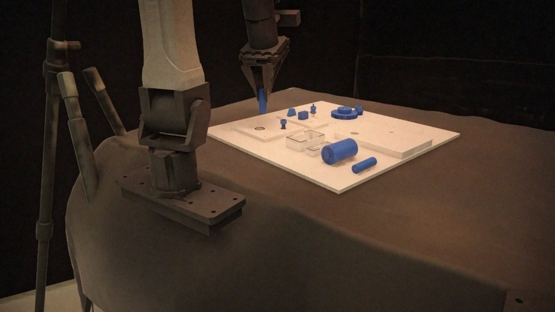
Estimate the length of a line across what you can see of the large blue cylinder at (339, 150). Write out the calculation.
True span: about 6.6 cm
Opposite edges: (321, 157), (357, 145)
Span in pixels = sqrt((357 - 321)^2 + (157 - 145)^2) = 38 px
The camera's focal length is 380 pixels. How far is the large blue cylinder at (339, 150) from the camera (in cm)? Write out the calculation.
Depth = focal length * true span / span in pixels = 380 * 6.6 / 38 = 66.0 cm
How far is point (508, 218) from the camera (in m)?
0.481
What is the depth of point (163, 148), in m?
0.488
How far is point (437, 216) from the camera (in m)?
0.485
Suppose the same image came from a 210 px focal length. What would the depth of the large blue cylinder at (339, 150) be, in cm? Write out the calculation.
Depth = focal length * true span / span in pixels = 210 * 6.6 / 38 = 36.5 cm
